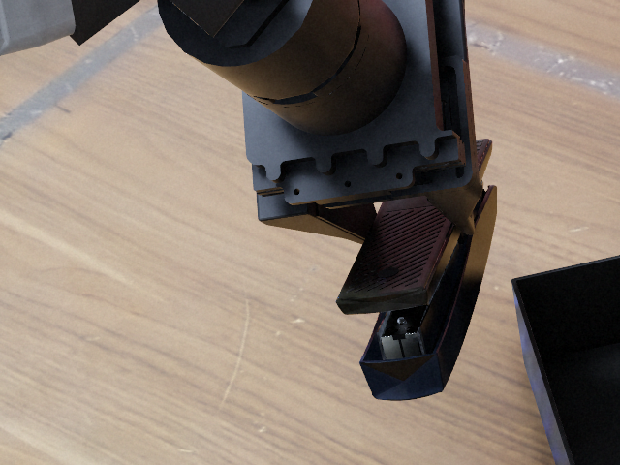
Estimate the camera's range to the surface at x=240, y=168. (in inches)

50.4 inches.

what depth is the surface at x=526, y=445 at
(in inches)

43.0 inches.

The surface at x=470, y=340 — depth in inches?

45.3 inches.

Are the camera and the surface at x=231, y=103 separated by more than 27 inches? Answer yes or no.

Yes.

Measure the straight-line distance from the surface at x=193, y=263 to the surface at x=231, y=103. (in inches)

5.2 inches.

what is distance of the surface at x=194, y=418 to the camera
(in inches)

44.9 inches.

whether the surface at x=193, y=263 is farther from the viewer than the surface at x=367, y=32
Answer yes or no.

Yes.

